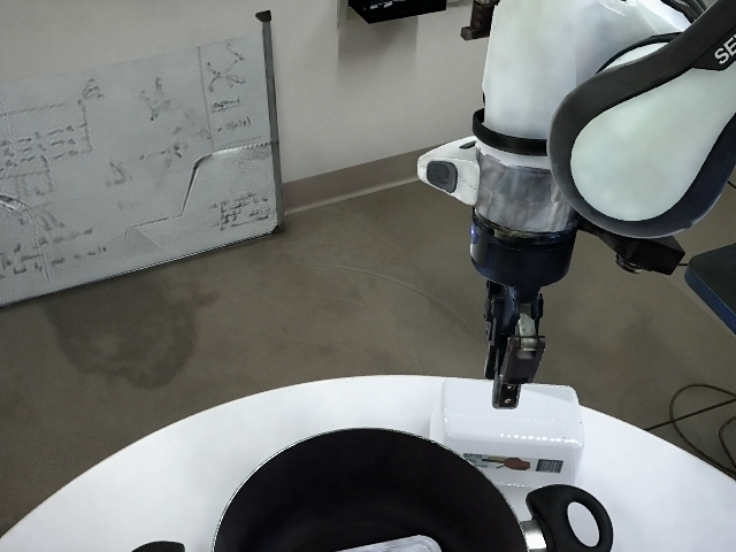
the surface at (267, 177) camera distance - 7 feet
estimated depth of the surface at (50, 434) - 6 feet
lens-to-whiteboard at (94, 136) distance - 6 feet
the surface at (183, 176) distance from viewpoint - 7 feet
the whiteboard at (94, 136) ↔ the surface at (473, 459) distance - 4 feet
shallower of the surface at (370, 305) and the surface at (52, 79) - the surface at (52, 79)
